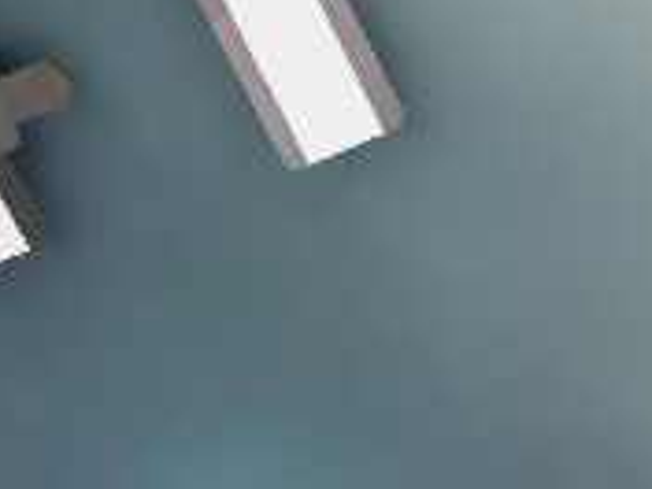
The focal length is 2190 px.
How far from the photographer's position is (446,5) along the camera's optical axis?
188mm

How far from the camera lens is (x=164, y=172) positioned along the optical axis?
19.4 centimetres

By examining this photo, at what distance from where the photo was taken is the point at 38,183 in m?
0.20

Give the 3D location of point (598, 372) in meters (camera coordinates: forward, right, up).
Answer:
(0.206, 0.026, -0.012)

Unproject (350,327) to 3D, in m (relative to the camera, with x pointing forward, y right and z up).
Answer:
(0.203, 0.002, -0.008)

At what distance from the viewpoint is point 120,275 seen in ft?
0.65

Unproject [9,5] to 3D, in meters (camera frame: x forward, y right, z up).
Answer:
(0.187, -0.027, 0.020)

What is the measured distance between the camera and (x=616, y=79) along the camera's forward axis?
192 millimetres

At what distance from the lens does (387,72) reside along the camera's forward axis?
0.625 ft

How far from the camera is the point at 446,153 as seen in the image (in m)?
0.19

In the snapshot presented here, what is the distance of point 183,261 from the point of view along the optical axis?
19.9 cm

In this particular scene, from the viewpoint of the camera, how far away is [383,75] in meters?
0.19
